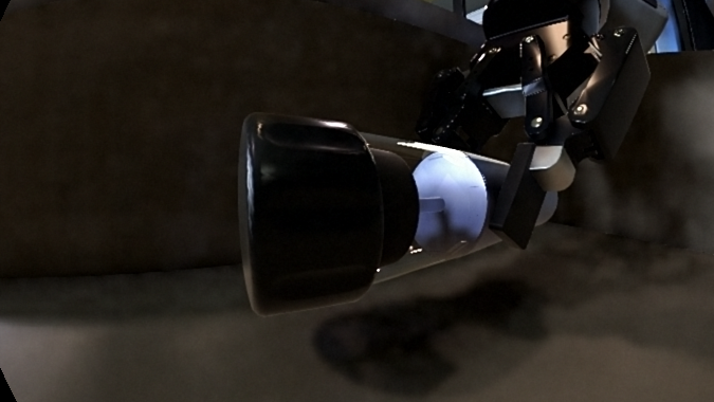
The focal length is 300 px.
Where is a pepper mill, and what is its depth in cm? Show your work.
Pixel: (404, 209)
Edges: (363, 132), (363, 295)
Apparent size = 295 - 132 = 163 px
Physical size: about 4.6 cm
Distance = focal length * physical size / apparent size = 300 * 4.6 / 163 = 8.5 cm
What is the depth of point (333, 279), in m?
0.069
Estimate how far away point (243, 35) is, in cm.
14.6
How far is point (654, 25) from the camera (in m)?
0.128
